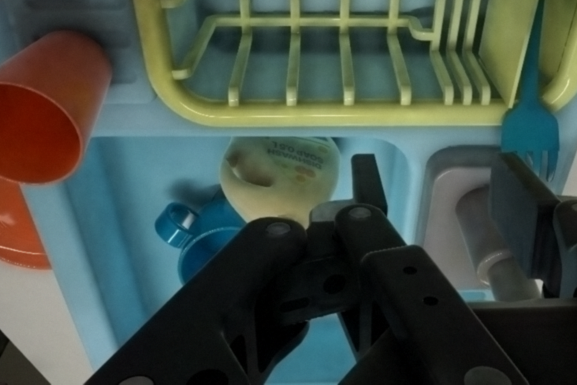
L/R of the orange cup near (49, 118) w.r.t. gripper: Left.
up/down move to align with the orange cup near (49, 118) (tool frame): Up by 3 millimeters.
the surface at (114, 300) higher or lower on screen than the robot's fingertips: Lower.
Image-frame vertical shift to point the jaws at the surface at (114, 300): Down.
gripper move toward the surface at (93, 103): Left by 115 millimeters / up by 14 millimeters / forward by 38 millimeters.
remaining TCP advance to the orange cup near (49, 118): 57 millimeters.
